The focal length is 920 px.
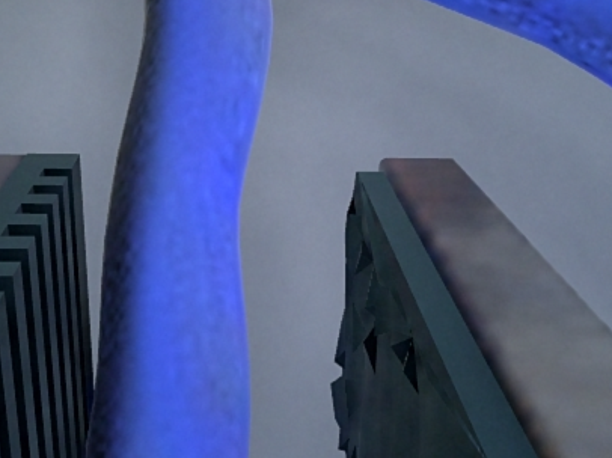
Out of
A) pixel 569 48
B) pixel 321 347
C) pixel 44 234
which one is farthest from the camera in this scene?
pixel 321 347

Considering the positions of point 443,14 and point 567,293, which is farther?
point 443,14

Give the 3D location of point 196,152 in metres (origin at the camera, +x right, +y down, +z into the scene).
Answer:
(-0.009, -0.006, 0.075)

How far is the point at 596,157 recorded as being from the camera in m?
0.127

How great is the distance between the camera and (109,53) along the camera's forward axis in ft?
0.420

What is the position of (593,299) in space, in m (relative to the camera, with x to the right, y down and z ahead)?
(0.037, 0.009, 0.122)

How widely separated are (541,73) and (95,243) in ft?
0.212

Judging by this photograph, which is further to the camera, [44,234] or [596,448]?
[44,234]

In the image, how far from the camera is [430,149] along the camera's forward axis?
126 millimetres

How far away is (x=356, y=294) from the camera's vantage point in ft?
0.221

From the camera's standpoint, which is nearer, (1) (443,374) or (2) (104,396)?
(1) (443,374)

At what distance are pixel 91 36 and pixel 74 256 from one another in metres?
0.068

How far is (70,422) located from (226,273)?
18mm

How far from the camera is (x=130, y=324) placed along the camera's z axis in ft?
0.231

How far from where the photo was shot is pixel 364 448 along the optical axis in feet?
0.201

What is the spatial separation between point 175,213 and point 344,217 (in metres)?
0.053

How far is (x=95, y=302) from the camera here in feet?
0.390

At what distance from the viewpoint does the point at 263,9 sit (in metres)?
0.081

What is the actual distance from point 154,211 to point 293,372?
5.0 cm

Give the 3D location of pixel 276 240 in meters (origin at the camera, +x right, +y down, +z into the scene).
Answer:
(-0.004, 0.002, 0.122)

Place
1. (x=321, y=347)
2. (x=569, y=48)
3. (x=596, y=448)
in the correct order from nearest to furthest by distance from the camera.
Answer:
(x=596, y=448) < (x=569, y=48) < (x=321, y=347)

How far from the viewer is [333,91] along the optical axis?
0.128m
